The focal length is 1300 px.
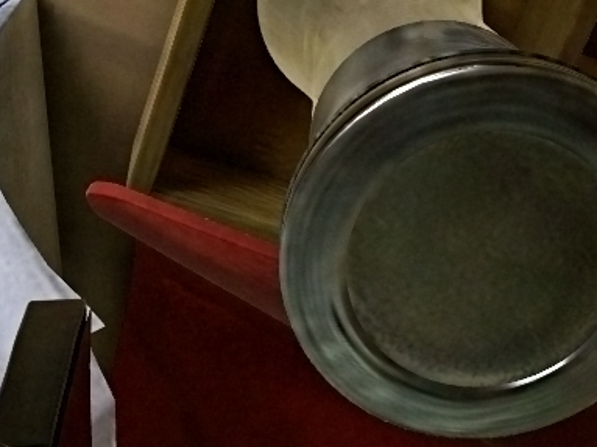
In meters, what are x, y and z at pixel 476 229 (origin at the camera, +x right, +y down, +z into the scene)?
(0.027, 0.001, 0.200)

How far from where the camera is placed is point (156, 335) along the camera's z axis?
0.418 m

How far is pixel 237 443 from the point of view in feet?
1.427

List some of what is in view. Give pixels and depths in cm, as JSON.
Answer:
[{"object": "steel container", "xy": [510, 190], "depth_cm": 19.8}]

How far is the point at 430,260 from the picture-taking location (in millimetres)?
202

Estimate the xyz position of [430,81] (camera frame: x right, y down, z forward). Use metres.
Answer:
(0.019, -0.020, 0.191)

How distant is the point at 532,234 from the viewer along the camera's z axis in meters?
0.201

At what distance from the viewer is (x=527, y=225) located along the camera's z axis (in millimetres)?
200

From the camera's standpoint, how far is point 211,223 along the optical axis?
29.7cm

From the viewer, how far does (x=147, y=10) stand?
0.384 m

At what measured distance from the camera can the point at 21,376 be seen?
13.1 centimetres
